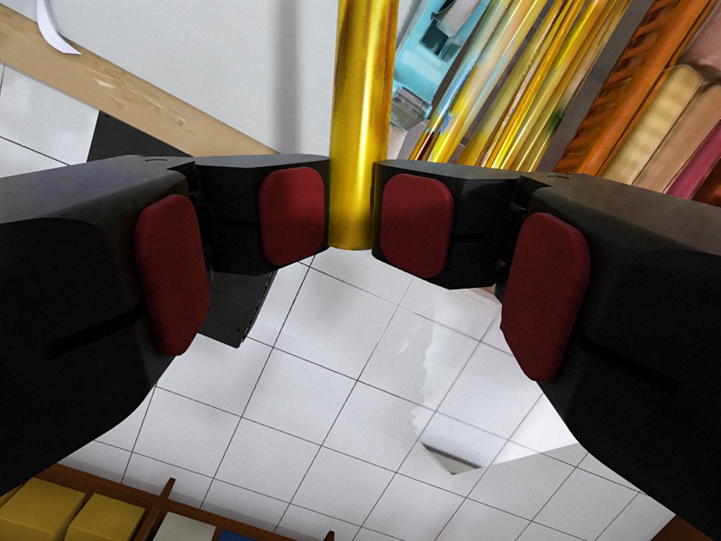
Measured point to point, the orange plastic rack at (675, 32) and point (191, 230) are 385 millimetres apart.
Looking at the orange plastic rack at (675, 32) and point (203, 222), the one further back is the orange plastic rack at (675, 32).
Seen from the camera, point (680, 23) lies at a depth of 265 millimetres.
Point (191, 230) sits 83 millimetres from the camera.
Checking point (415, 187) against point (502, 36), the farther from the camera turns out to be point (502, 36).
